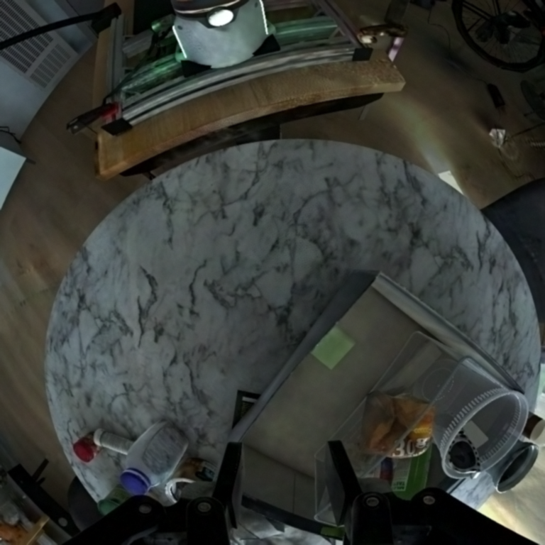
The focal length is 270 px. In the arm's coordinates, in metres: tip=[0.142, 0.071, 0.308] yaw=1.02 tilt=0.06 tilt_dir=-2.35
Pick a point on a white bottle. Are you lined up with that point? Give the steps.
White bottle: pixel (157, 445)
Going straight down, the gripper lands at: (287, 338)
Gap right in the image ≈ -0.176 m
Gap up in the image ≈ -0.154 m
Image right, in the arm's axes = (cos(yaw), sin(yaw)) = (cos(1.02), sin(1.02)) = (0.523, 0.852)
Image up, in the arm's axes = (-sin(yaw), cos(yaw)) = (-0.852, 0.523)
Move = gap right × image right + gap up × image up = -0.176 × (0.523, 0.852) + (-0.154) × (-0.852, 0.523) = (0.039, -0.230) m
Goal = tip + move = (0.142, 0.071) + (0.039, -0.230) = (0.181, -0.159) m
Length of the move = √(0.039² + (-0.230)²) = 0.233 m
Lined up (within 0.02 m)? 0.233 ≥ 0.02, so no
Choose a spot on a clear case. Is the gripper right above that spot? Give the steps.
Clear case: pixel (400, 409)
Going straight down, the gripper lands at: (287, 338)
Gap right in the image ≈ 0.125 m
Gap up in the image ≈ -0.060 m
Image right, in the arm's axes = (cos(yaw), sin(yaw)) = (cos(1.02), sin(1.02)) = (0.523, 0.852)
Image up, in the arm's axes = (-sin(yaw), cos(yaw)) = (-0.852, 0.523)
Move = gap right × image right + gap up × image up = 0.125 × (0.523, 0.852) + (-0.060) × (-0.852, 0.523) = (0.116, 0.075) m
Goal = tip + move = (0.142, 0.071) + (0.116, 0.075) = (0.258, 0.146) m
Length of the move = √(0.116² + 0.075²) = 0.138 m
Lined up (within 0.02 m)? 0.138 ≥ 0.02, so no
